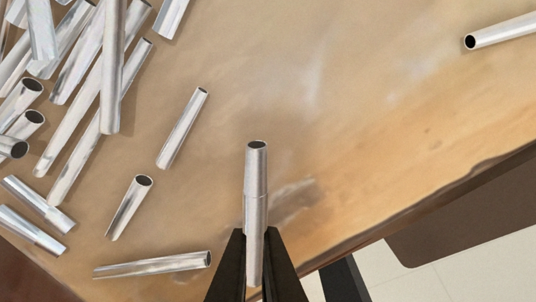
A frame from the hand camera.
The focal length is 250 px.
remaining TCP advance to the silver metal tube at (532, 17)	3.4 cm
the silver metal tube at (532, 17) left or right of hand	right
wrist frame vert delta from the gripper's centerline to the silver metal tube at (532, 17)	up: 7.4 cm
